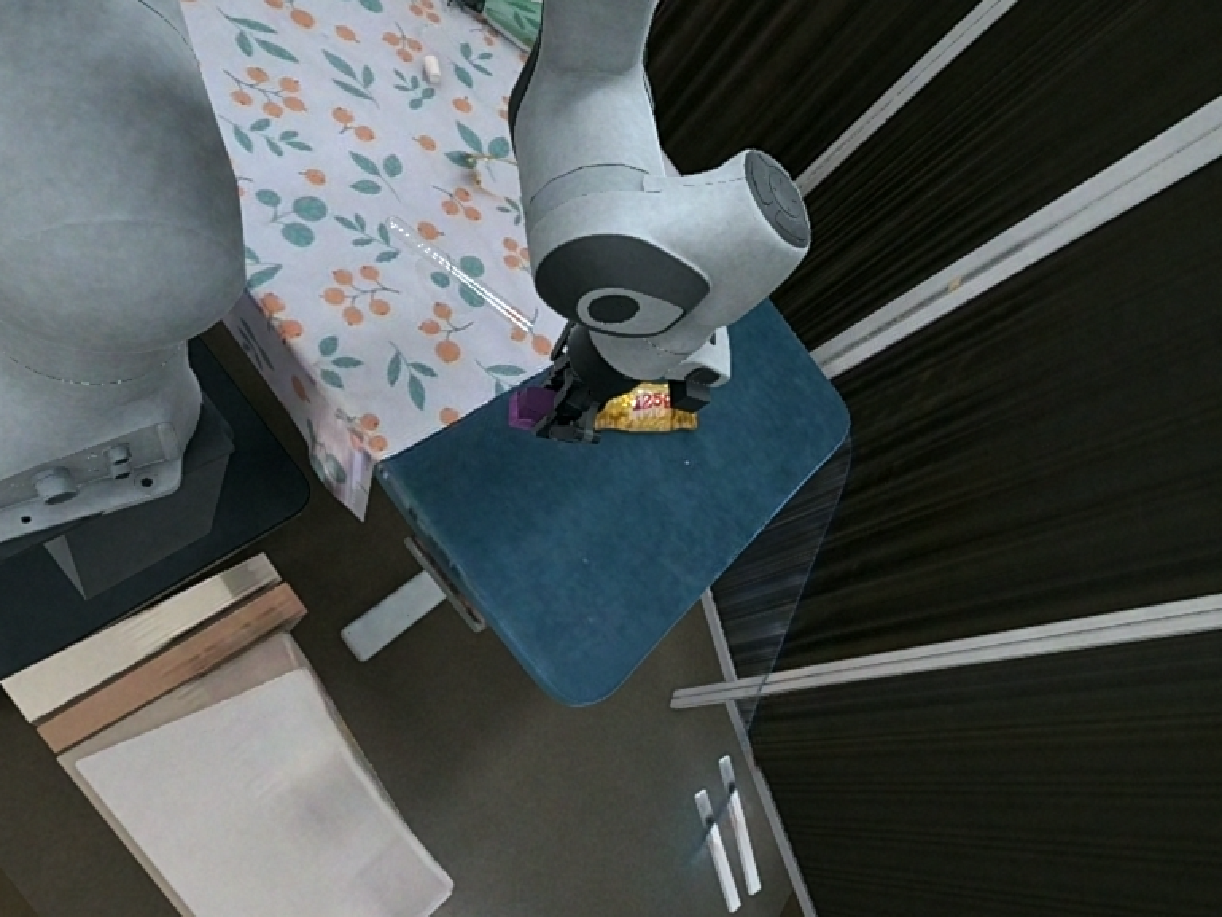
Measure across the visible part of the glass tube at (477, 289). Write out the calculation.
Actual size ≈ 19.5 cm
Edges: (386, 219), (530, 329)
Size in pixels = √((530 − 386)² + (329 − 219)²) = 181 px
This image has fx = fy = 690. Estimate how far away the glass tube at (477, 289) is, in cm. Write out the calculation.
Depth = focal length × actual size ÷ size in pixels = 690 × 19.5 ÷ 181 = 74.3 cm
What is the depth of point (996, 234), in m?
0.996
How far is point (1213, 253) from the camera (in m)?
0.803
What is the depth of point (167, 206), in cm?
26.4
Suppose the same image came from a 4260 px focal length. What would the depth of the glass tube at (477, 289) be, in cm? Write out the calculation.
Depth = focal length × actual size ÷ size in pixels = 4260 × 19.5 ÷ 181 = 459.0 cm
